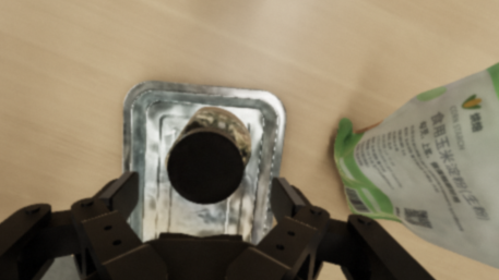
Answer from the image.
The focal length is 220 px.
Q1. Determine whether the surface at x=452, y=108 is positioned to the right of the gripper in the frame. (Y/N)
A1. Y

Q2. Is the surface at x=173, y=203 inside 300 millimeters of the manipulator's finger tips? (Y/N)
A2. Y

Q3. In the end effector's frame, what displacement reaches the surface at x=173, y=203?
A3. left by 48 millimeters, down by 84 millimeters, forward by 129 millimeters

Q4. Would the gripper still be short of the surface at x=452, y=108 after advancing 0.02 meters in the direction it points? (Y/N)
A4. N

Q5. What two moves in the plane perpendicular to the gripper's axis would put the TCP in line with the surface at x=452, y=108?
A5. right by 170 millimeters, up by 50 millimeters

